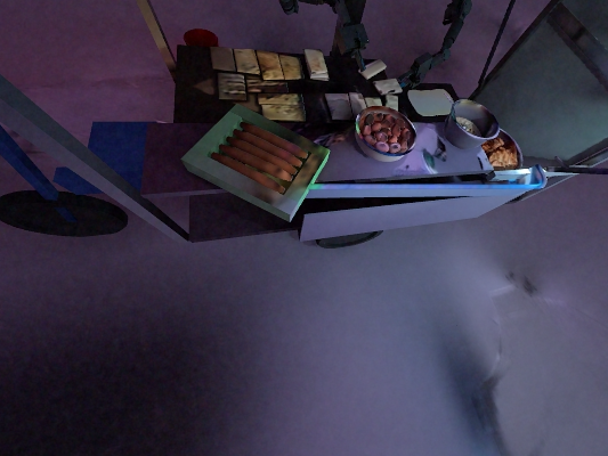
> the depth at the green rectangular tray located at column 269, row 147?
754 mm
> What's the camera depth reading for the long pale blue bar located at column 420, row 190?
825 mm
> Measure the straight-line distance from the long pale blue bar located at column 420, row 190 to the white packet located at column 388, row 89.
624 mm
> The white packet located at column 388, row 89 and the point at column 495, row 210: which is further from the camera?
the point at column 495, row 210
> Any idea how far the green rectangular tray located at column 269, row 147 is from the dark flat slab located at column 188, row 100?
474 mm
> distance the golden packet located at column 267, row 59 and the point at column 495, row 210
2601 mm
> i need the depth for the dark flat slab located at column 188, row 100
954 mm
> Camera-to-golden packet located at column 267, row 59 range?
1079 mm
